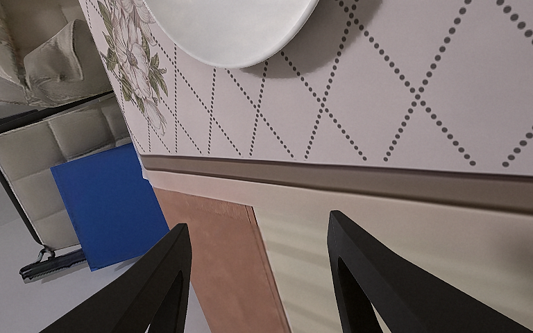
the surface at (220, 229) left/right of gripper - Left
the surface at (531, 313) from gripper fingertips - 20.5 centimetres
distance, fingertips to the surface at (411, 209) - 16.2 centimetres
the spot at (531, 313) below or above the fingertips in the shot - Below
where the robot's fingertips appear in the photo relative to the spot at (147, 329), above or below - Above
